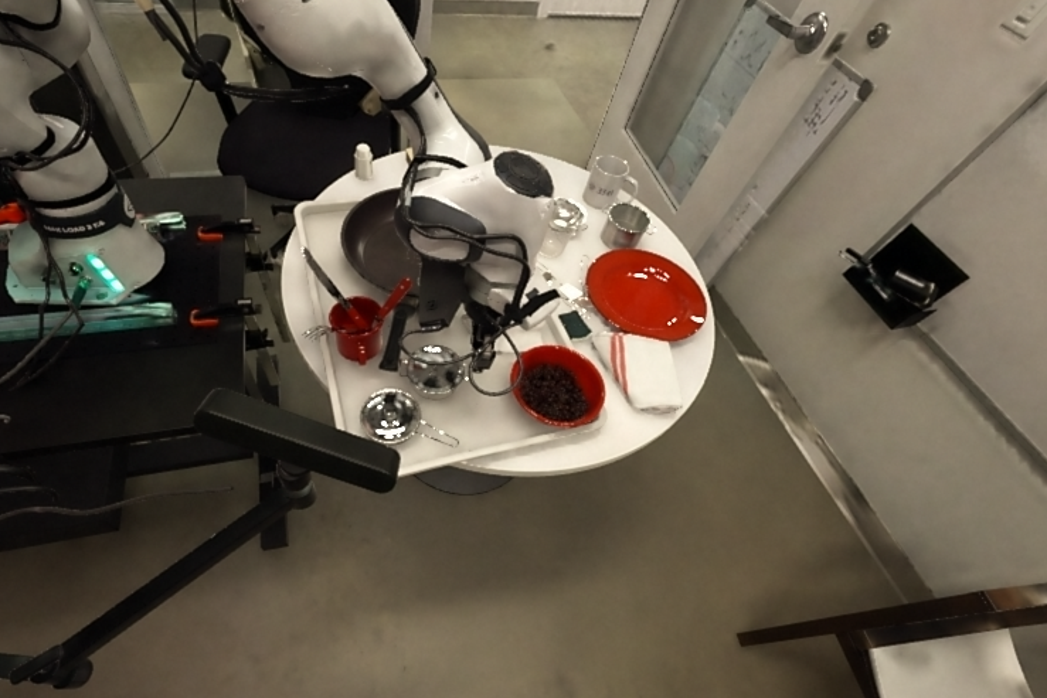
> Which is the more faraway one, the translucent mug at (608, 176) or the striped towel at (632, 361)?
The translucent mug
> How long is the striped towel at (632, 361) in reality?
17.1 centimeters
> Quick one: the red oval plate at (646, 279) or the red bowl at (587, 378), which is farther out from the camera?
The red oval plate
